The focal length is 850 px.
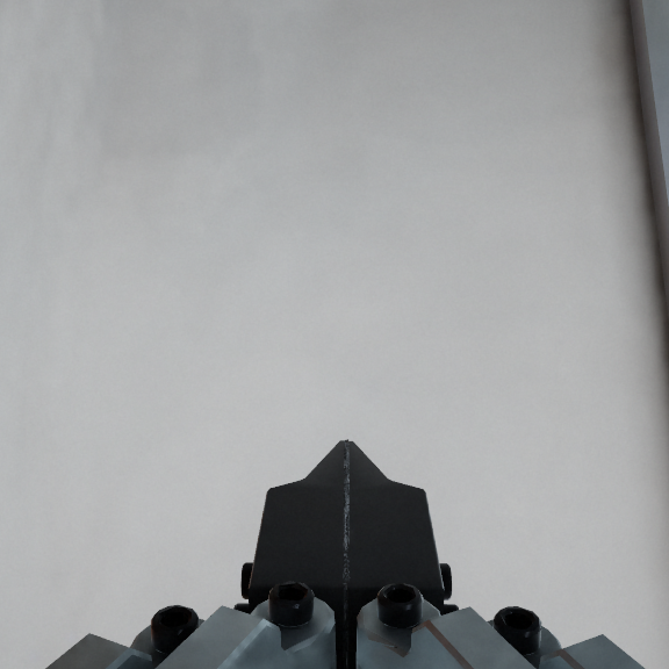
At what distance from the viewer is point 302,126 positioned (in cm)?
32.9

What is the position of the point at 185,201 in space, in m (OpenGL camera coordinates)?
(-0.056, 0.050, -0.323)

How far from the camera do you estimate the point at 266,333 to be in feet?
1.008

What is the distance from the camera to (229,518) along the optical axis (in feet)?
0.961

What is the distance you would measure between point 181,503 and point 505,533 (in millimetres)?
111

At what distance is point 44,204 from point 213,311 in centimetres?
8.1

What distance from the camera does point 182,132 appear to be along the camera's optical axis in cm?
33.2

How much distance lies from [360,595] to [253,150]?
246 millimetres

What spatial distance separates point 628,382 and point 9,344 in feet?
0.725

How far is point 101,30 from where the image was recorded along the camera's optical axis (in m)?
0.350

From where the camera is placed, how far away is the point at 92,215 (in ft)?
1.067

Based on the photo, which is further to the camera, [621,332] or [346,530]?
[621,332]

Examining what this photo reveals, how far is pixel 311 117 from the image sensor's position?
330 mm

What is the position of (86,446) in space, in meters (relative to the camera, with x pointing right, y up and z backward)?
(-0.087, -0.039, -0.301)

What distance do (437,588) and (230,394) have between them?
0.203 m

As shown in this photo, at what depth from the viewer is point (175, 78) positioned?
13.39 inches

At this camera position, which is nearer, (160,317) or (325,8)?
(160,317)

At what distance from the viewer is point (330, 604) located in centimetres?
10.7

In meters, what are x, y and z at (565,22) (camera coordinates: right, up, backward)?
(0.091, 0.123, -0.333)

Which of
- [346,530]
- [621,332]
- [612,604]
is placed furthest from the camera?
[621,332]

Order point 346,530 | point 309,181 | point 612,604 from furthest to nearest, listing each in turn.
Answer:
1. point 309,181
2. point 612,604
3. point 346,530

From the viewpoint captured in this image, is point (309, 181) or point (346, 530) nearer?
point (346, 530)

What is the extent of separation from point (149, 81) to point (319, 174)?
0.082 metres
